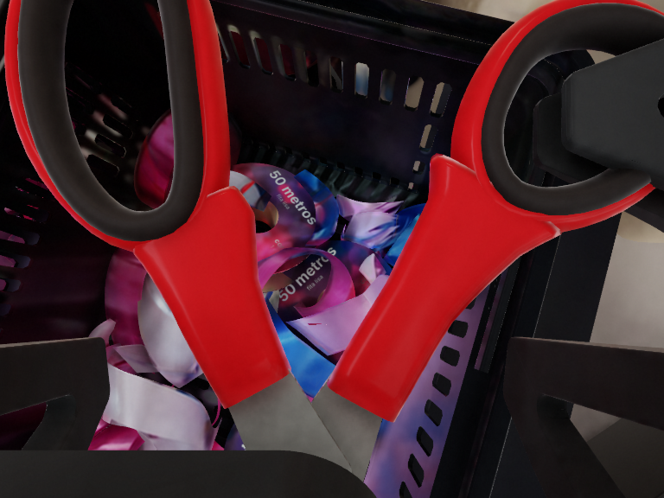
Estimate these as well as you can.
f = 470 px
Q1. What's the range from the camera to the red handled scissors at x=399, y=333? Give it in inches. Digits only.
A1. 3.4

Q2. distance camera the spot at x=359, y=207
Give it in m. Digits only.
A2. 0.401

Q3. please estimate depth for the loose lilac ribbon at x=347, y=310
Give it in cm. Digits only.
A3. 35.0

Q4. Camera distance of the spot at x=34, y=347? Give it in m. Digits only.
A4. 0.074

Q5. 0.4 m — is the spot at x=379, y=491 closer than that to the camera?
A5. yep

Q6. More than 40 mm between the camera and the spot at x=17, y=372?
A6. yep

